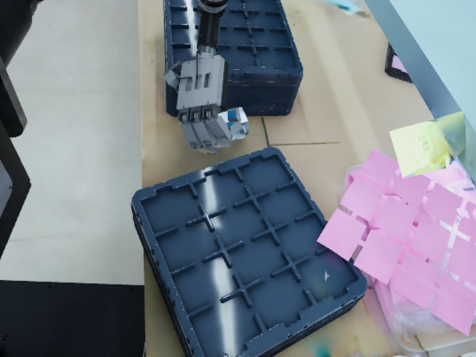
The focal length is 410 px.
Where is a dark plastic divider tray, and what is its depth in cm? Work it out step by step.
Position in the image: (257, 243)
Edges: (217, 164), (287, 341)
Apparent size = sqrt((287 - 217)^2 + (341 - 164)^2) = 190 px
Real size: about 38.2 cm
Depth = focal length * real size / apparent size = 410 * 38.2 / 190 = 82.4 cm
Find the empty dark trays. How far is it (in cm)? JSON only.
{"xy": [282, 95], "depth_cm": 111.8}
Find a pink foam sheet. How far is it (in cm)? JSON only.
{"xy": [409, 283], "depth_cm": 80.7}
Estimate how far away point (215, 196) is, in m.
0.874
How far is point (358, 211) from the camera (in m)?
0.891
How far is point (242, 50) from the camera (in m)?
1.101
